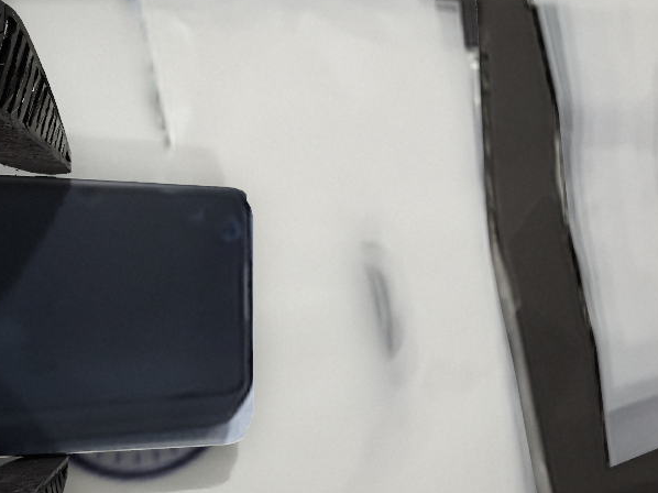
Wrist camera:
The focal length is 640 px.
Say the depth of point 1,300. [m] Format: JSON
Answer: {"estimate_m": 0.173}
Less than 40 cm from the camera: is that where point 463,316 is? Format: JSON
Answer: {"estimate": true}
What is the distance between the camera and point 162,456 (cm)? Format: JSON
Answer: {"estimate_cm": 20.7}
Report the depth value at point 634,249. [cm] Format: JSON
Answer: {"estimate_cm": 30.6}
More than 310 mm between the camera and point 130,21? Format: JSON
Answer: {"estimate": false}
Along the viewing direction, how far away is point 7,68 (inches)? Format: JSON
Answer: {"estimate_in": 5.5}
